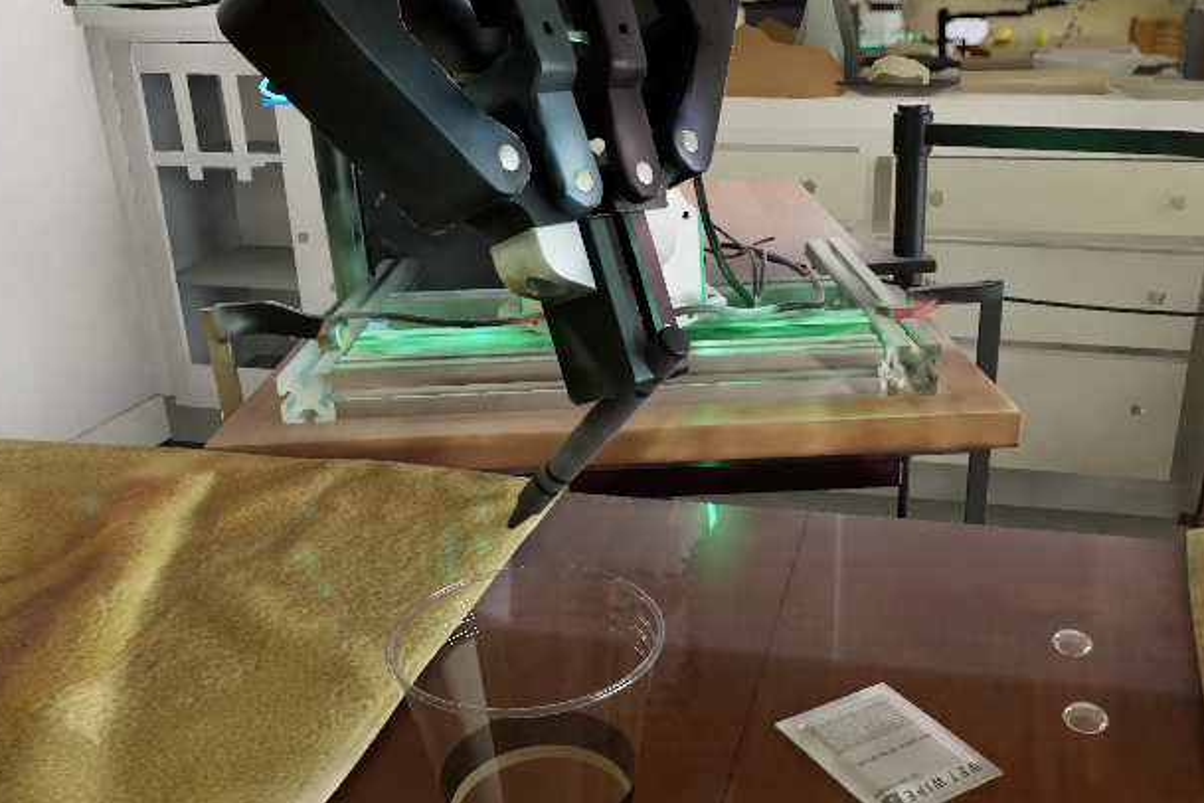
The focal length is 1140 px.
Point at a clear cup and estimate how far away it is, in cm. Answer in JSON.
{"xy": [524, 675], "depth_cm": 44.9}
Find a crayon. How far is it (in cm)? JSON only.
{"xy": [590, 430], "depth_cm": 26.1}
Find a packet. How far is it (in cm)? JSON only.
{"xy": [860, 742], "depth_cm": 50.5}
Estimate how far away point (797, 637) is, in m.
0.593
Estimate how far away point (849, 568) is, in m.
0.659
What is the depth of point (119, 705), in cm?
53.6
